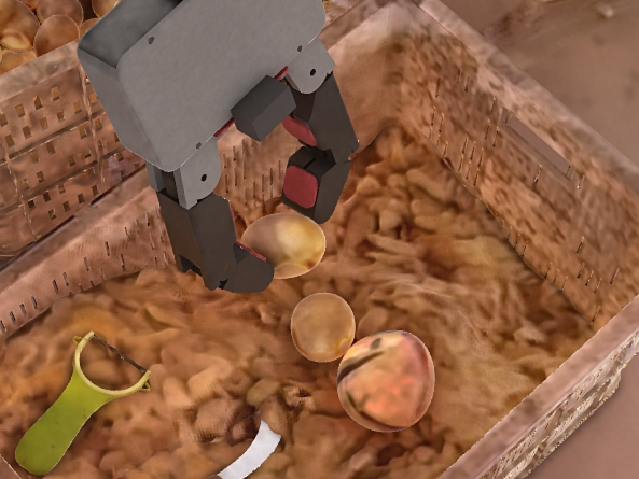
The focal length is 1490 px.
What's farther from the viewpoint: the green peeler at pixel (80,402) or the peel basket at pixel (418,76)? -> peel basket
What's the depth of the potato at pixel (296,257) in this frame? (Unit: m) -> 1.195
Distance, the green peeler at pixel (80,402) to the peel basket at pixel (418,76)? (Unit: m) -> 0.429
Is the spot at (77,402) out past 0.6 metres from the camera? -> Yes.
